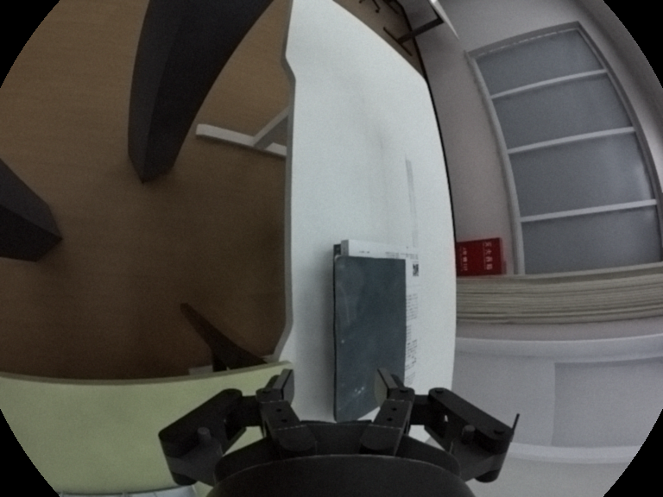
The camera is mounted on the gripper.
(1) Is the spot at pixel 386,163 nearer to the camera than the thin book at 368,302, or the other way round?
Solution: The thin book at 368,302.
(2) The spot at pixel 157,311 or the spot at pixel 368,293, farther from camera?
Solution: The spot at pixel 157,311.
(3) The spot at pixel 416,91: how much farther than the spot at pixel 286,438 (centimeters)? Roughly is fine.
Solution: About 60 centimetres.
